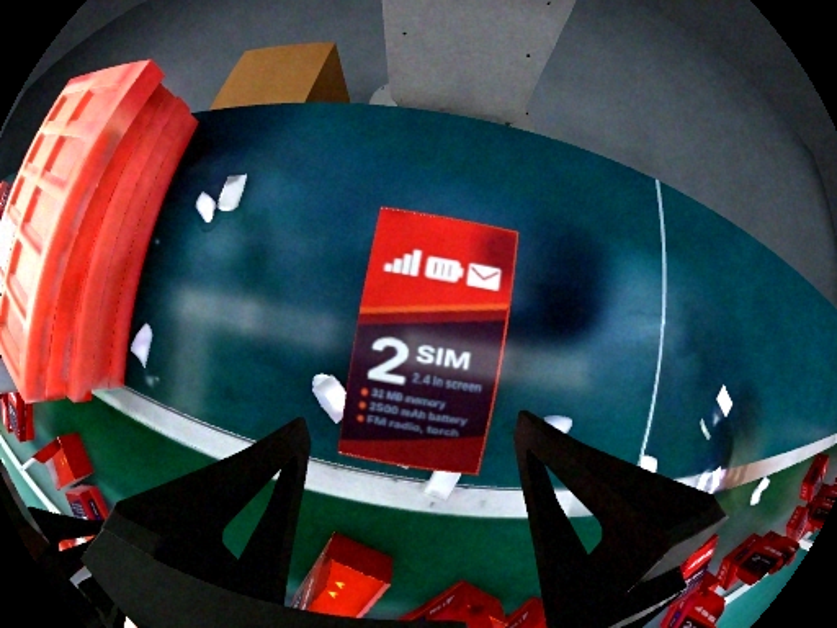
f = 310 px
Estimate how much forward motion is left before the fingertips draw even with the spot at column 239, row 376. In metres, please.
0.182 metres
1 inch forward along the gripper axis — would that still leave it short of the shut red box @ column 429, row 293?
yes
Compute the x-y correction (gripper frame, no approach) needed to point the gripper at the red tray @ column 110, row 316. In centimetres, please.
left by 39.9 centimetres and down by 2.6 centimetres
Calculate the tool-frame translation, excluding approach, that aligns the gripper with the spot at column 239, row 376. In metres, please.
left by 0.201 metres and down by 0.106 metres
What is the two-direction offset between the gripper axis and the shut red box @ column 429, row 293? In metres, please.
right by 0.009 metres and up by 0.027 metres
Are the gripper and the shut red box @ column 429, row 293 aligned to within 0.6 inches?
no
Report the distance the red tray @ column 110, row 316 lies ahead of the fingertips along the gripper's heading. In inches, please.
6.6 inches
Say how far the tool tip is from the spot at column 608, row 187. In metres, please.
0.406 metres
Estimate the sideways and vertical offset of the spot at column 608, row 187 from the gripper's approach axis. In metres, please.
right by 0.259 metres and up by 0.106 metres
